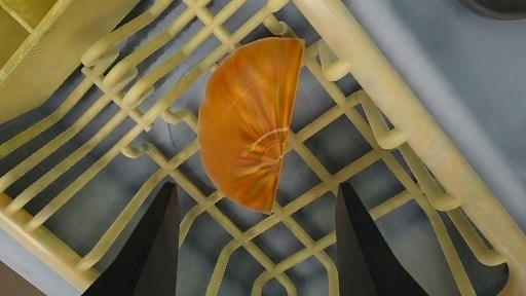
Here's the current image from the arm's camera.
Query: is it lined up with the yellow dish drainer at pixel (36, 69) within 4.2 cm or not
Result: no
Query: is it lined up with the spot at (3, 186) within 4 cm or not
Result: no
Query: is it lined up with the spot at (397, 151) within 3 cm or not
Result: no
